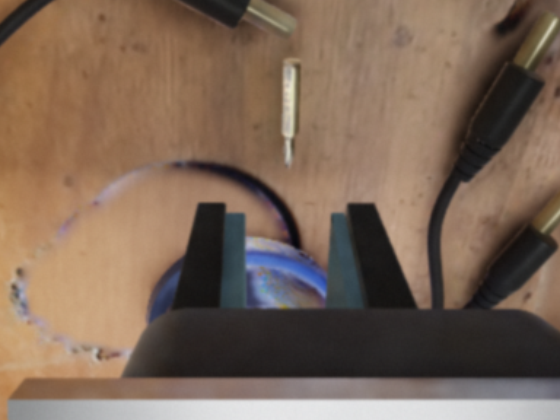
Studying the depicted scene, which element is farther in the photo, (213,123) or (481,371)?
(213,123)

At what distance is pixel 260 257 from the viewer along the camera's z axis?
0.639 ft

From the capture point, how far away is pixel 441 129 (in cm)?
18.7

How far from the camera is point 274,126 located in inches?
7.29

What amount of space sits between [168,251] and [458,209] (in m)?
0.08

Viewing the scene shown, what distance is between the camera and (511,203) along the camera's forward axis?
199 millimetres

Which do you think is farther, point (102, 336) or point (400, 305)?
point (102, 336)

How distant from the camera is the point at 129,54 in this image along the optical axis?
17.4 centimetres

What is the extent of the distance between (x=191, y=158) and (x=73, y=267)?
4.8 cm

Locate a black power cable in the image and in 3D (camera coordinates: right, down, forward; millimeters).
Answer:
(512, 105), at (53, -24, 174)

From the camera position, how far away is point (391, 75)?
0.18 meters

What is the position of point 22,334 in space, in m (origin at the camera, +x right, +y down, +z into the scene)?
(-0.075, 0.036, 0.217)

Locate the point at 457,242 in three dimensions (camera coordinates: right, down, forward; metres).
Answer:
(0.047, 0.009, 0.205)

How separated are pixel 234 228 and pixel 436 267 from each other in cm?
10.8

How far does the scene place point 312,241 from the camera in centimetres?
20.3

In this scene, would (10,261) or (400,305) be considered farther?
(10,261)

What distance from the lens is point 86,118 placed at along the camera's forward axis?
0.598 ft
